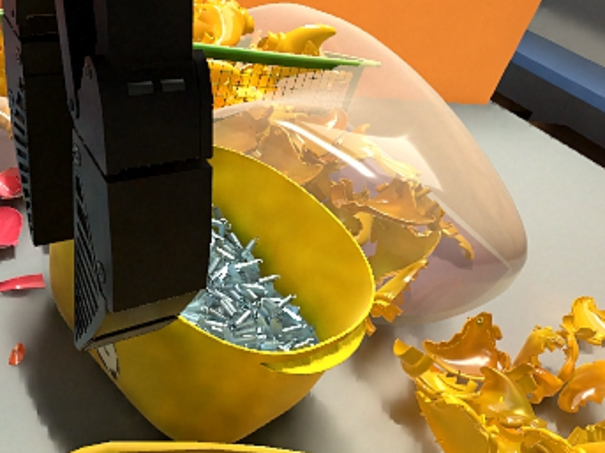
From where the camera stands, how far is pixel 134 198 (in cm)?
12.7

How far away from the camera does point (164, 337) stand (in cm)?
29.0

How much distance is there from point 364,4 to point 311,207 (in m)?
0.595

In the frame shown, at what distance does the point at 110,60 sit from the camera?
115 millimetres

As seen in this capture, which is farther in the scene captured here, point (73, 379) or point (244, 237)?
point (244, 237)

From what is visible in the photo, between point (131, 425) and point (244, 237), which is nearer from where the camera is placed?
point (131, 425)

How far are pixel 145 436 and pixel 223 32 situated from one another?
41.4 cm

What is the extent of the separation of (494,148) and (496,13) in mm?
261

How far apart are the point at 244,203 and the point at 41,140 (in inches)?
10.43

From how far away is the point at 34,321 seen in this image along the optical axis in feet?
1.261

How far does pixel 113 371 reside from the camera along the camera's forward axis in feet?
1.133

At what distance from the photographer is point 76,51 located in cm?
12.5

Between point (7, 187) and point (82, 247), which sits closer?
point (82, 247)

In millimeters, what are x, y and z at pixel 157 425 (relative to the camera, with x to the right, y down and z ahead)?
(-82, 113, 337)

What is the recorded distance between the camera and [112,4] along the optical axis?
11.1 cm

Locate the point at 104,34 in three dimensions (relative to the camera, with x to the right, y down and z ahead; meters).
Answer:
(-0.038, -0.037, 0.115)

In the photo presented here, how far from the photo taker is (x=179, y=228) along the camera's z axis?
13.7 centimetres

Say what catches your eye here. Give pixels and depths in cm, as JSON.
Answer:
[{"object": "green basket", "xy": [249, 55], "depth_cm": 51.4}]
